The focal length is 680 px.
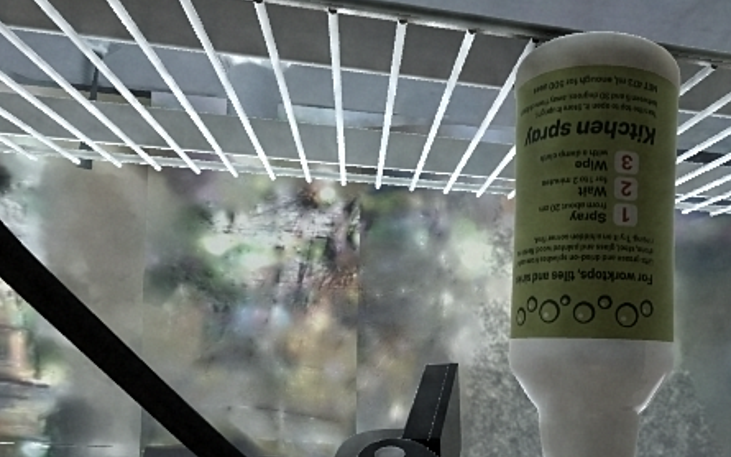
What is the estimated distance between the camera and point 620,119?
0.790ft

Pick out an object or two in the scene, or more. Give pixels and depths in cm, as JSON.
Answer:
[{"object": "kitchen spray bottle", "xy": [592, 349], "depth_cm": 22.6}]

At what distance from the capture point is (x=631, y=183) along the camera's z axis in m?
0.24

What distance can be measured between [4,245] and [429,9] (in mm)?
195

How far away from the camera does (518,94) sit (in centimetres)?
27.6

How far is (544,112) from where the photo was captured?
0.838ft

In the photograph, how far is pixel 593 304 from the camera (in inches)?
9.05

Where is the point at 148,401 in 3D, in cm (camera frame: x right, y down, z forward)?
(-3.3, 2.9, 11.8)

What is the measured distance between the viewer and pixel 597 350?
0.23 meters

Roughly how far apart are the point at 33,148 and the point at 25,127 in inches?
2.88

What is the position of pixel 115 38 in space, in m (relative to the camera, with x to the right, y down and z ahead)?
(-0.094, -0.073, 0.327)

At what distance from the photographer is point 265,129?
0.49m

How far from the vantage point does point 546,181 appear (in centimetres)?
25.0
